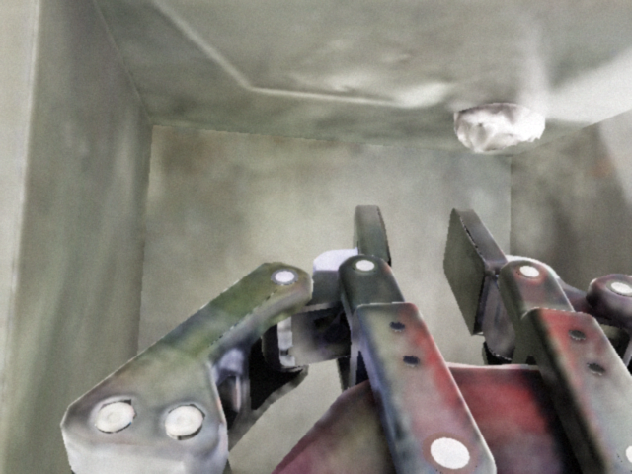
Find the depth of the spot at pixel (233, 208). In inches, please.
12.7
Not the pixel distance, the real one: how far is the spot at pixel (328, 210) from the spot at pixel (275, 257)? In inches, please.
1.8
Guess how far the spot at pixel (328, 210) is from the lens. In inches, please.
13.1
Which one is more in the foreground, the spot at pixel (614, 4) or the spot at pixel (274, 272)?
spot at pixel (274, 272)
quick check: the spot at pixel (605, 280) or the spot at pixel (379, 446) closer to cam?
spot at pixel (379, 446)
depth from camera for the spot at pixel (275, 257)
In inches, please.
12.8
